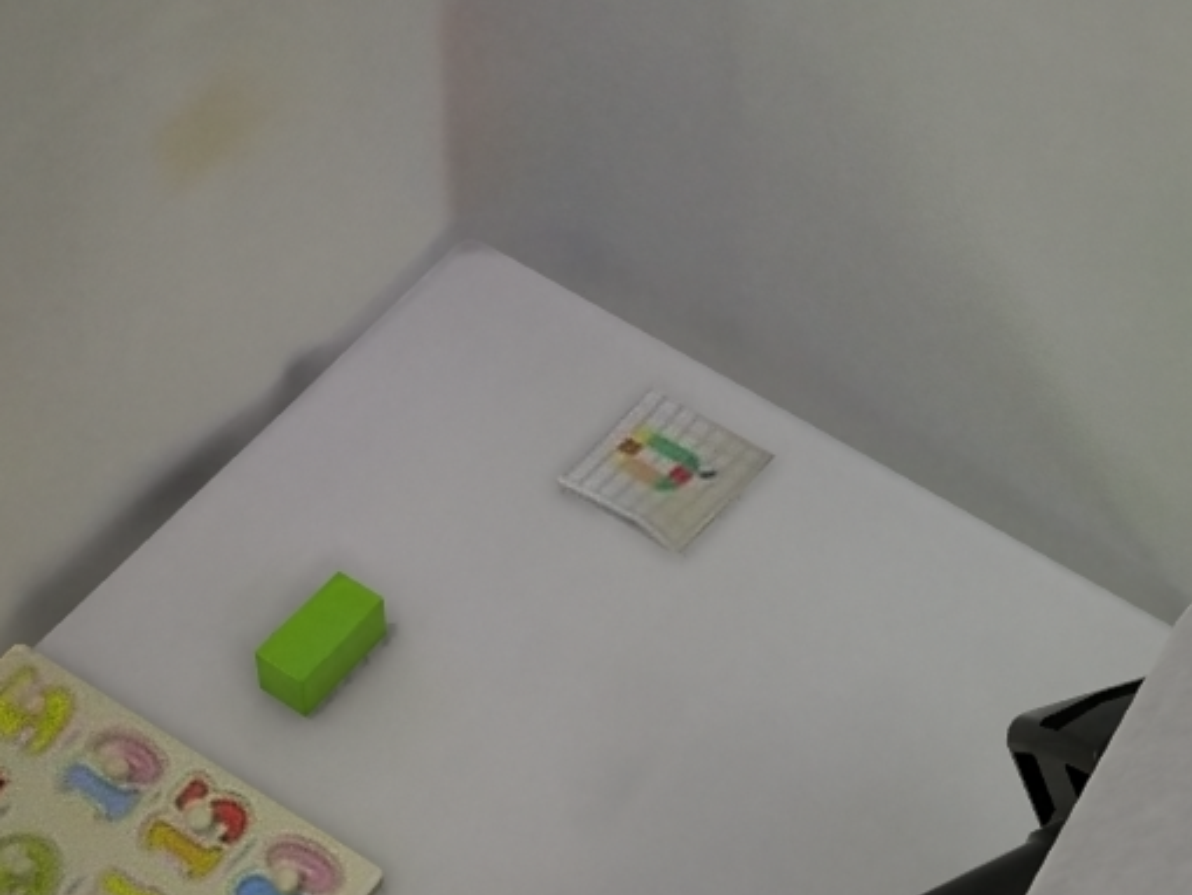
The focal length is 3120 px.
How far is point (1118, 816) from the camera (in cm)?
63.3
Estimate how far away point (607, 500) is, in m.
1.586
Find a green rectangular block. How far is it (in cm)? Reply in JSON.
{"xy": [298, 643], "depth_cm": 148.5}
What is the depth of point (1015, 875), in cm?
108.4
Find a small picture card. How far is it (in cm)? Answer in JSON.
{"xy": [654, 474], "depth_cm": 159.8}
